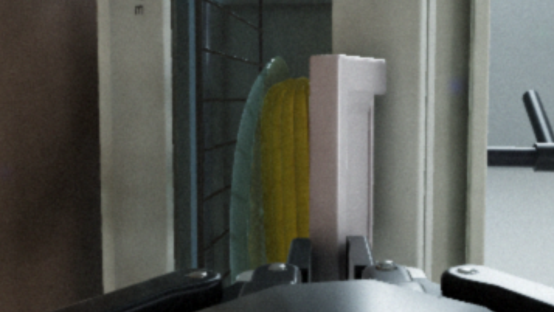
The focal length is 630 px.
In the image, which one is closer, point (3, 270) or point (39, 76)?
point (3, 270)

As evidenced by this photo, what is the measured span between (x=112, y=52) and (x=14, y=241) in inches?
3.69

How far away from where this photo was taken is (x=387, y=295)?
0.060m

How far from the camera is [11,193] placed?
0.283m

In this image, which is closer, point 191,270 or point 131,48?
point 191,270

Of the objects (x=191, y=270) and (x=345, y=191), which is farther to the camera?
(x=345, y=191)

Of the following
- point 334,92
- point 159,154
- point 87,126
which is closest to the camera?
point 334,92

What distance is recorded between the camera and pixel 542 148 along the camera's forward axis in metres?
0.997

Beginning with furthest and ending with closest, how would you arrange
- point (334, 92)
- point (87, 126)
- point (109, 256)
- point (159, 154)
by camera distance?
1. point (87, 126)
2. point (109, 256)
3. point (159, 154)
4. point (334, 92)

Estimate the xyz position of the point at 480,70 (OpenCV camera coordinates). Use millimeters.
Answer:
(87, -37, 264)

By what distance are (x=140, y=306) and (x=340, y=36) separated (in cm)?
12.0

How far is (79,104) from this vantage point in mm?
342

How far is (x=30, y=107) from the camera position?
29.6 cm

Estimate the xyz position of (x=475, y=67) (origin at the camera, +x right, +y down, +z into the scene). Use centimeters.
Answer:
(8.5, -3.8, 26.4)

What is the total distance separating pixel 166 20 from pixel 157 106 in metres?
0.036

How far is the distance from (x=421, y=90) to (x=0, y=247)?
190mm

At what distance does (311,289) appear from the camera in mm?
63

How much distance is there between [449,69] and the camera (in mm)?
276

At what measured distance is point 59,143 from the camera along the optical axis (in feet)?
1.058

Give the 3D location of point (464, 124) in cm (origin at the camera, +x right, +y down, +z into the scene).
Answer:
(8.4, -1.4, 27.7)

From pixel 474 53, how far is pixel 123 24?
15.4cm

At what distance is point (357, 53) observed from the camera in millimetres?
211

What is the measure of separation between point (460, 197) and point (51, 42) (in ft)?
0.682
